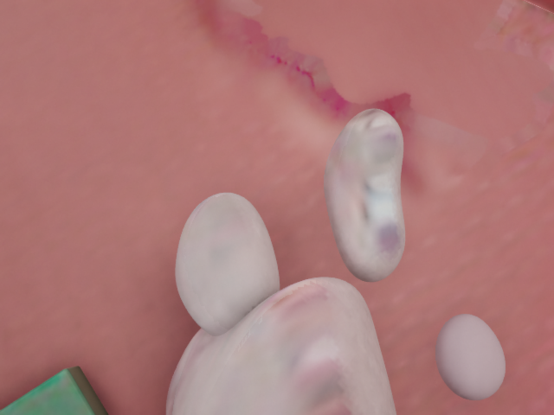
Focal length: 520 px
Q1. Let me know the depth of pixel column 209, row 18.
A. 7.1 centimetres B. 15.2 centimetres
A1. B

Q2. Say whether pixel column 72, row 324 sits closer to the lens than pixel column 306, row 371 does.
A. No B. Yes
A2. A

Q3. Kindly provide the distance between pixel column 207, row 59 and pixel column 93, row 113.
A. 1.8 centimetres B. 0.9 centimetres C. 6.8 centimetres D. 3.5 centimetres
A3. D

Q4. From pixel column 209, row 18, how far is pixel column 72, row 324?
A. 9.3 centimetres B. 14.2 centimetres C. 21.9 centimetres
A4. A

